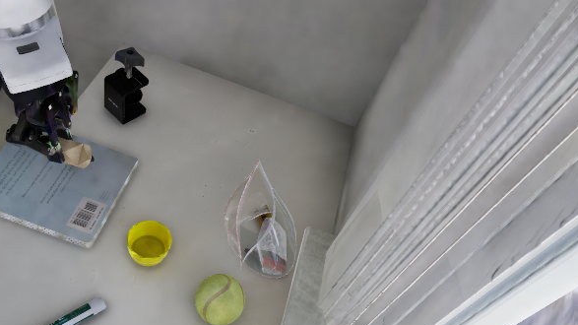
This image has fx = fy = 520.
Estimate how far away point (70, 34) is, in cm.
98.2
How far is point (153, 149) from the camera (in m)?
0.817
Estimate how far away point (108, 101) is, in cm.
82.3
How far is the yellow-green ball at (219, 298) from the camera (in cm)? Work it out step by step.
Actual size ≈ 6.3 cm
Edge pixels: (202, 281), (238, 318)
Apparent size = √((238 - 202)² + (318 - 281)²) = 52 px
Distance from the camera = focal length · actual size / apparent size = 520 · 6.3 / 52 = 63.0 cm
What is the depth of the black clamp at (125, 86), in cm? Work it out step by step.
Actual size ≈ 6.2 cm
Edge pixels: (104, 86), (144, 86)
Apparent size = 144 - 104 = 40 px
Distance from the camera = focal length · actual size / apparent size = 520 · 6.2 / 40 = 80.6 cm
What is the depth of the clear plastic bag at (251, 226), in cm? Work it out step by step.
Actual size ≈ 9.4 cm
Edge pixels: (227, 237), (288, 210)
Apparent size = √((288 - 227)² + (237 - 210)²) = 67 px
Distance from the camera = focal length · actual size / apparent size = 520 · 9.4 / 67 = 73.0 cm
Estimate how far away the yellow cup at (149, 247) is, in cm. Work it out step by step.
Actual size ≈ 6.1 cm
Edge pixels: (149, 220), (149, 265)
Apparent size = 265 - 220 = 45 px
Distance from the camera = focal length · actual size / apparent size = 520 · 6.1 / 45 = 70.5 cm
